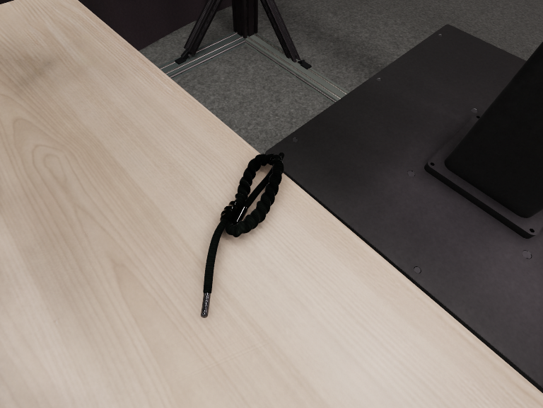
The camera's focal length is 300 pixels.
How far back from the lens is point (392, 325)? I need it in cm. 16.5
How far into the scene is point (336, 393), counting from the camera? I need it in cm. 14.8
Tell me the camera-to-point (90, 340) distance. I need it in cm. 15.5
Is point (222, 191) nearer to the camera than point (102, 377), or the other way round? point (102, 377)
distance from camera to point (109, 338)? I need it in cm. 15.6
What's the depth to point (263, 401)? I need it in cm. 14.5
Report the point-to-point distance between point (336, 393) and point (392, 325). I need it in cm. 4.7
